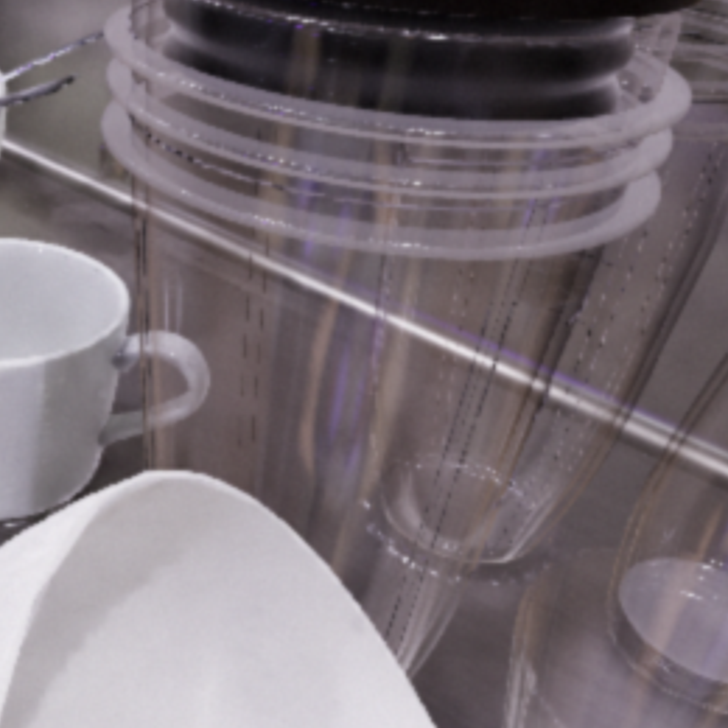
Report the point-to-point distance between point [225, 513] and the clear blender cup seen at [404, 303].
4.9 cm
Report the point-to-point distance between point [133, 600] and point [127, 443].
18.1 cm
Report the point-to-point distance between point [435, 161] and point [208, 527].
7.5 cm
camera to the clear blender cup seen at [404, 303] distance pls
14.6 cm
Pick the nearer of point [225, 513] and point [443, 712].
point [225, 513]
distance from camera to point [127, 443]?
33.8 cm
